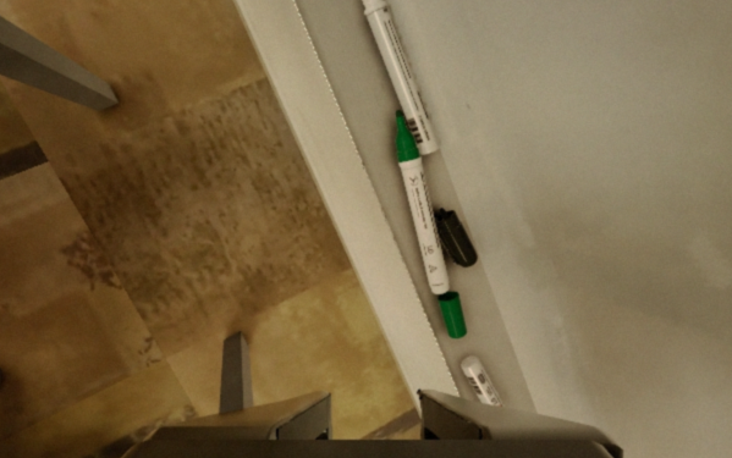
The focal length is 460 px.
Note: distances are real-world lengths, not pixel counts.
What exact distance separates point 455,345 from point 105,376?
100.5 centimetres

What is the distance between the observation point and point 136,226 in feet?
3.41

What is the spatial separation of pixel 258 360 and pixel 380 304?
0.34m

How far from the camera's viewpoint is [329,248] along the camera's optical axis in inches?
45.84

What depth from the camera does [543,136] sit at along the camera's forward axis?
0.21 metres

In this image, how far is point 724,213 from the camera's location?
0.470ft

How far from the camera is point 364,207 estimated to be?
773mm

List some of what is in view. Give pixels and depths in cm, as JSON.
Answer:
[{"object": "green marker", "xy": [405, 144], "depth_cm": 30.2}, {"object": "black cap", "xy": [458, 242], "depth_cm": 32.1}, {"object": "green cap", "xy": [456, 321], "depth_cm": 33.0}]

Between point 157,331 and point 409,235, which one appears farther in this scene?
point 157,331

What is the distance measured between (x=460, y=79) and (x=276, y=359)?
1040 mm

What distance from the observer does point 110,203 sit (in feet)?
3.34

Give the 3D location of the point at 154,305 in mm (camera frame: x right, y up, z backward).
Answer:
(-485, -177, -1072)

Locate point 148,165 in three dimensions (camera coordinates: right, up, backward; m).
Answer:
(-0.479, 0.140, -1.028)

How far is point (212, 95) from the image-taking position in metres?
1.04

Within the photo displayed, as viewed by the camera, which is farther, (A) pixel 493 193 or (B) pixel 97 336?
(B) pixel 97 336

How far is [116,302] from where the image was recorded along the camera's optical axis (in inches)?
41.31

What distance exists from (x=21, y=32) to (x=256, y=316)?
74.2 centimetres
